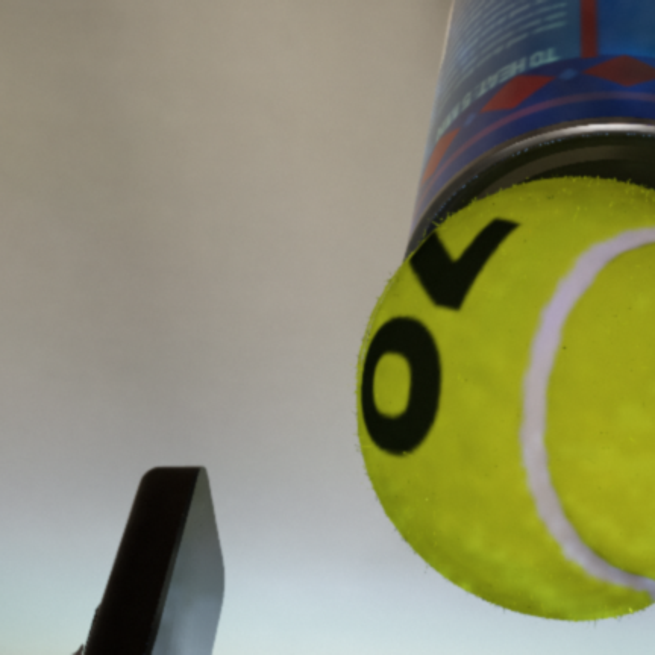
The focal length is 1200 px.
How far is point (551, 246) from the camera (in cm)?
15.9
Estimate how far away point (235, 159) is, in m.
0.329
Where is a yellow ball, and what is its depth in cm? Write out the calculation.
Location: (522, 452)
Endpoints: (526, 615), (626, 183)
Apparent size = sqrt((626 - 526)^2 + (615 - 183)^2) = 443 px
True size ≈ 6.2 cm
Depth = focal length * true size / apparent size = 1200 * 6.2 / 443 = 16.8 cm
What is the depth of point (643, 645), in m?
0.463
